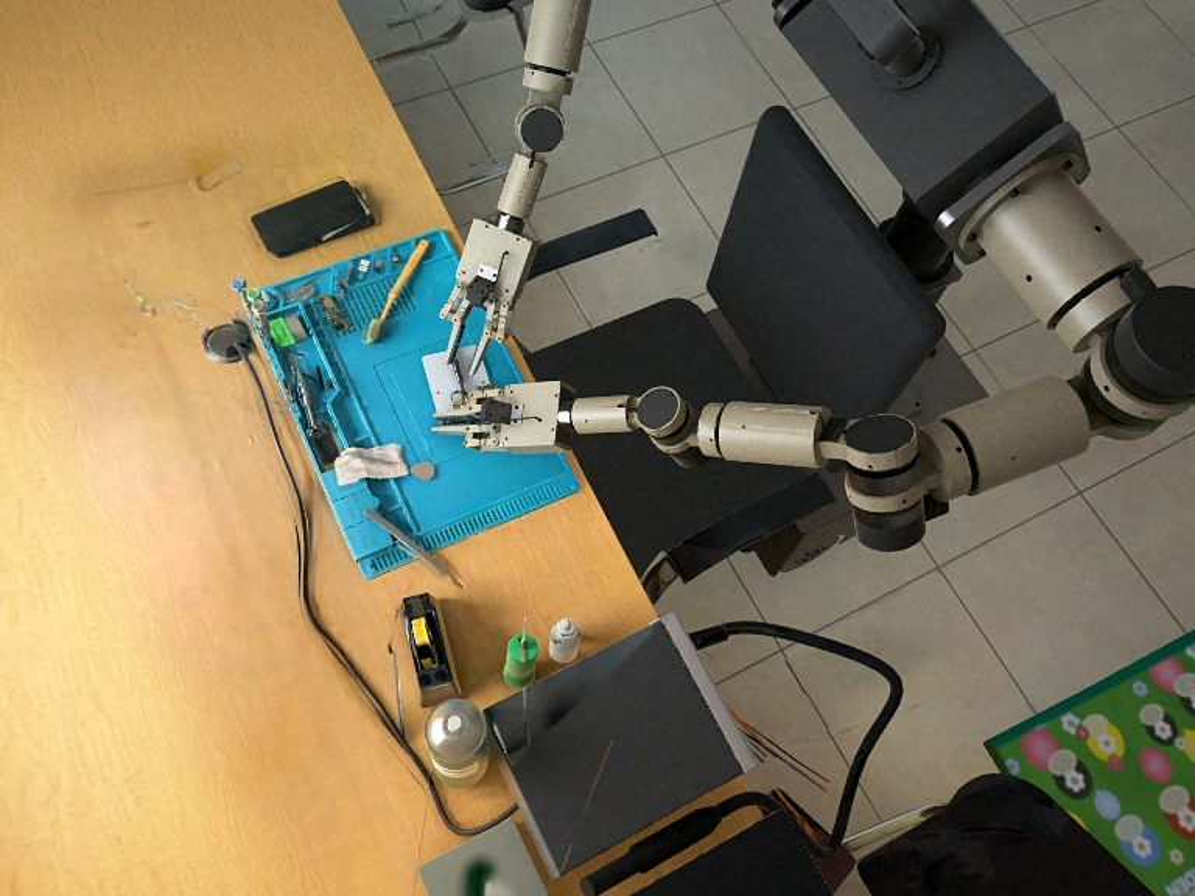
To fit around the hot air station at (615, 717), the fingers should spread 0.25 metres.
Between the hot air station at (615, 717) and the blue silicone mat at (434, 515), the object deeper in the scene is the blue silicone mat.
